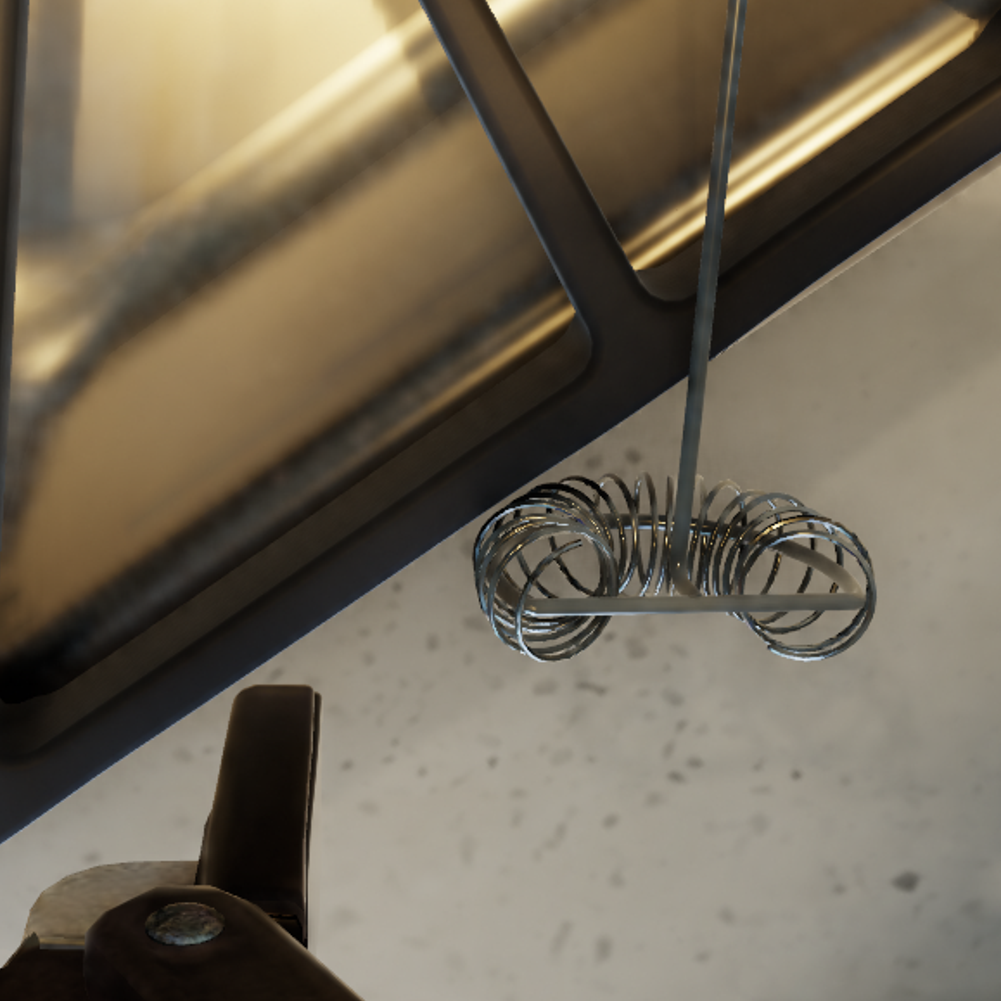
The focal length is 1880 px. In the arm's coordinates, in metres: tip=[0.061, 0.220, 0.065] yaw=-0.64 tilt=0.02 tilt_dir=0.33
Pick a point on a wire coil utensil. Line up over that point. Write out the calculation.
Wire coil utensil: at (599, 600)
Spot straight below the gripper: (582, 434)
Gap right in the image ≈ -0.003 m
Gap up in the image ≈ -0.010 m
Image right, in the arm's axes = (cos(yaw), sin(yaw)) = (cos(-0.64), sin(-0.64)) = (0.802, -0.597)
Image up, in the arm's axes = (-sin(yaw), cos(yaw)) = (0.597, 0.802)
Move = gap right * image right + gap up * image up = -0.003 * (0.802, -0.597) + (-0.010) * (0.597, 0.802) = (-0.008, -0.006) m
New position = tip + move = (0.061, 0.220) + (-0.008, -0.006) = (0.053, 0.214) m
Distance to move = sqrt((-0.008)^2 + (-0.006)^2) = 0.010 m
Lined up before moving (within 0.02 m)? 0.010 < 0.02, so yes
